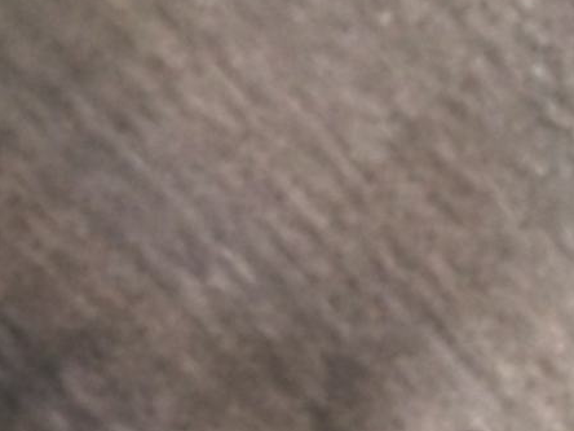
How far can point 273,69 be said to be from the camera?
135mm

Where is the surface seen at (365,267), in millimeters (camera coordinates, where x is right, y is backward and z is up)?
(13, -146, -8)

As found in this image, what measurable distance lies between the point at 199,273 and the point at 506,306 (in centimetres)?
5.2

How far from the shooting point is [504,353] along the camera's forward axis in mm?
154

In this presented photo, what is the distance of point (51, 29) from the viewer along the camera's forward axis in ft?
0.418

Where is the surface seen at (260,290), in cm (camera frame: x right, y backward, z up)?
(-0.5, -14.4, -1.2)

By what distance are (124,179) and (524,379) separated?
0.251 feet

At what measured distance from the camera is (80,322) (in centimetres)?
14.1

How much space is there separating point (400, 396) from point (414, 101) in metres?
0.050

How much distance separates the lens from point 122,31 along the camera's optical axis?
5.09 inches

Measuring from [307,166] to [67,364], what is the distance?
0.051m

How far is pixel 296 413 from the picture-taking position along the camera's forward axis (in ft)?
0.494

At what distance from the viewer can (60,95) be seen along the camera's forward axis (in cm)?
13.0

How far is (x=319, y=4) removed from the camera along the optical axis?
0.134 meters

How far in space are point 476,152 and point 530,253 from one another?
2.0 centimetres

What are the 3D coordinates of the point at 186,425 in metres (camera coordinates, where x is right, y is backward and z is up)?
(-0.017, -0.148, -0.035)

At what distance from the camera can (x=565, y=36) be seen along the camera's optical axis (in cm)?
14.4
